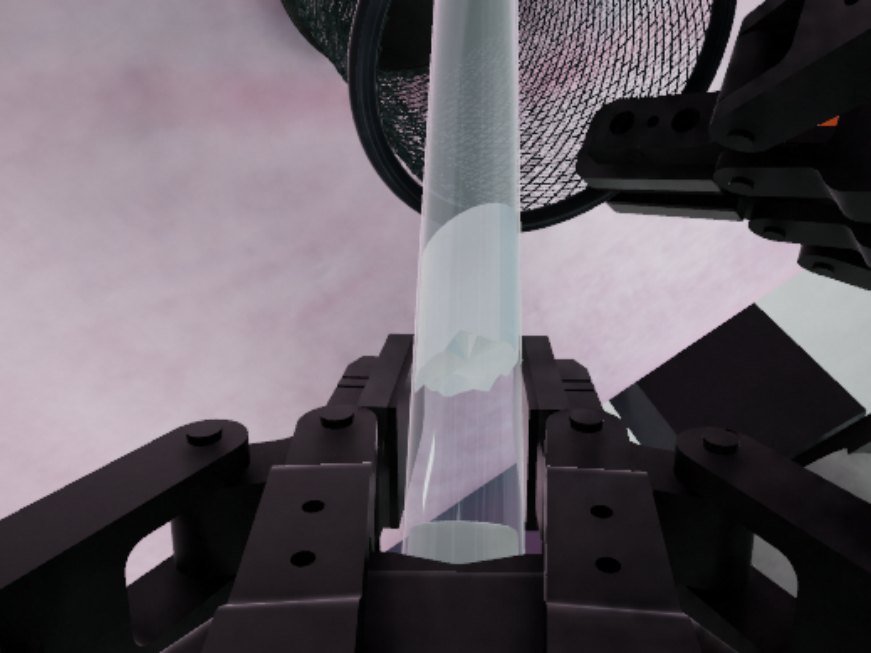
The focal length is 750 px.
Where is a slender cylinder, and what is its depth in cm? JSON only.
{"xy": [453, 368], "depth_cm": 12.9}
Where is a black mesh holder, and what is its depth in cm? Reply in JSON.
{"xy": [358, 19], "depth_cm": 13.6}
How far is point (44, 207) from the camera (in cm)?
23.5
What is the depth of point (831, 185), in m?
0.135
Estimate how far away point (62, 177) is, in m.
0.231
